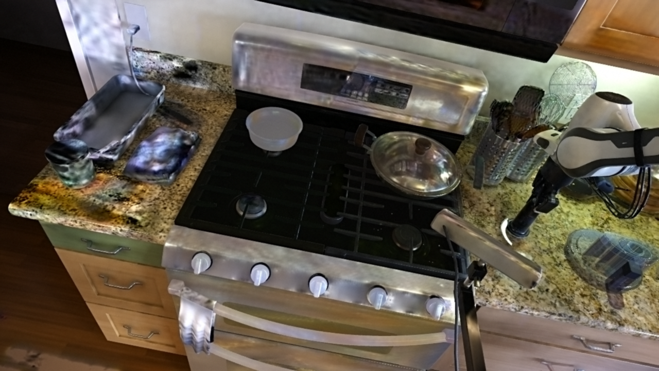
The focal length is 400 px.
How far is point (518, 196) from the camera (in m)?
1.28
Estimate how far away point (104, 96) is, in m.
1.27
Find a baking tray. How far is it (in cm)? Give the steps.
Location: (106, 128)
Opposite edges: (90, 97), (137, 134)
Size in pixels = √((137 - 90)² + (134 - 97)²) = 60 px
Real size ≈ 18.3 cm
Depth = focal length · real size / size in pixels = 400 · 18.3 / 60 = 122.0 cm
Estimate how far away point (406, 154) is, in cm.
113.2
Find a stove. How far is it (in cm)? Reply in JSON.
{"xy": [399, 264], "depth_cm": 100.1}
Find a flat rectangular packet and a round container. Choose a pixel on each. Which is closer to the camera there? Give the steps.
Flat rectangular packet: pixel (161, 150), depth ≈ 114.8 cm
Round container: pixel (260, 123), depth ≈ 127.8 cm
Depths: 114.8 < 127.8
Closer to the camera: flat rectangular packet
